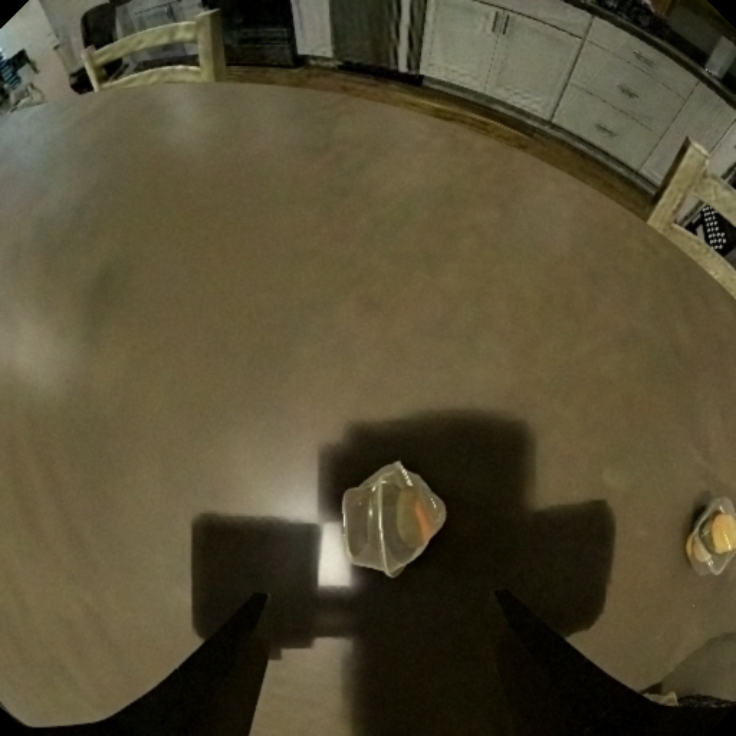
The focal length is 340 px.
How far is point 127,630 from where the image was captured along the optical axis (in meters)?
0.111

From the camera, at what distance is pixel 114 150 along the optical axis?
0.224 meters

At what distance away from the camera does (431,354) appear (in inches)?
6.27

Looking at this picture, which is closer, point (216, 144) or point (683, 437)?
point (683, 437)

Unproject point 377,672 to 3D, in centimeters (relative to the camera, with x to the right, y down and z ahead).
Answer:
(0.4, 13.7, 11.2)

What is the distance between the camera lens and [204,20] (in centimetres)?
28.5

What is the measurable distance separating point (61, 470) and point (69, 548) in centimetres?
4.5

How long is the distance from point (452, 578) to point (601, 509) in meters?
0.083

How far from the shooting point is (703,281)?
183 millimetres

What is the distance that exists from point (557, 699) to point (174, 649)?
16.8cm

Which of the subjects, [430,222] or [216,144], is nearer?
[430,222]

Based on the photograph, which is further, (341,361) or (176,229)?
(176,229)

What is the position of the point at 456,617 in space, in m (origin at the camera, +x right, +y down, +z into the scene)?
(0.039, 0.110, 0.121)

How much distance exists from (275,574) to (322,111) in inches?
12.34

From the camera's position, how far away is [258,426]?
0.485 feet

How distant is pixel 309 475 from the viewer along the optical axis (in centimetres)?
14.2

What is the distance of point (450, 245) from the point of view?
0.180m
